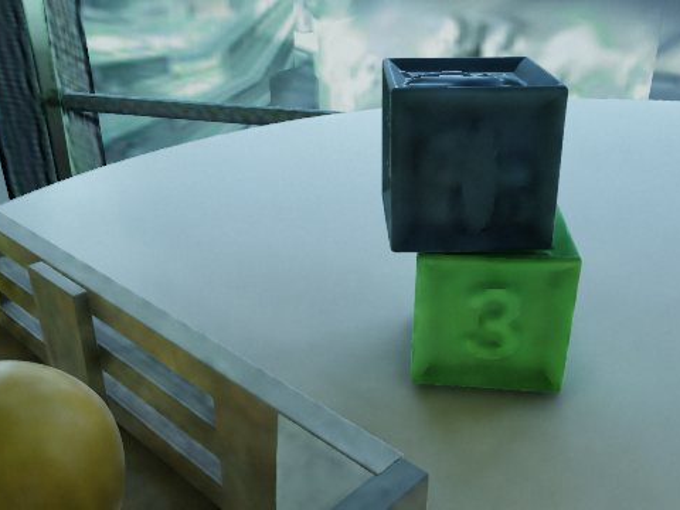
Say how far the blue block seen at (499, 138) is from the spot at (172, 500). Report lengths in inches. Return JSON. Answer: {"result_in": 5.8}
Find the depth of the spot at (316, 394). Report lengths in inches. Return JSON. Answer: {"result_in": 10.2}
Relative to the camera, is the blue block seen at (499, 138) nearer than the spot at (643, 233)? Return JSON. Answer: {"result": true}
